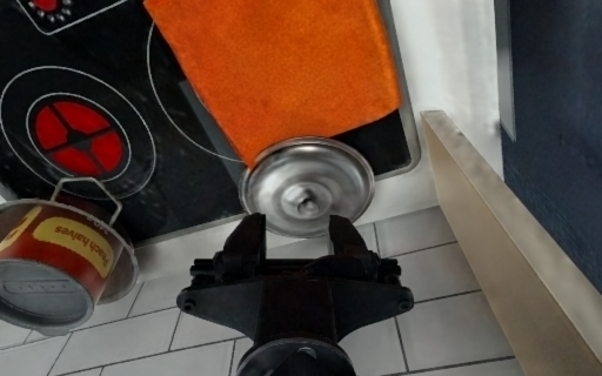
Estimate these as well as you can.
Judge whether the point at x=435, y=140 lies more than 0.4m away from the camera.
no
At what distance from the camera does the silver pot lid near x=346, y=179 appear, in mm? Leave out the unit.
228
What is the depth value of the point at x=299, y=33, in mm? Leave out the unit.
183
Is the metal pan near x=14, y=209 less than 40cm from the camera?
yes
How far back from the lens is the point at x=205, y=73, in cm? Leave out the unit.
19.3
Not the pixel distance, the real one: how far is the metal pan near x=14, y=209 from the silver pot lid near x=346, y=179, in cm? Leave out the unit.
21.4
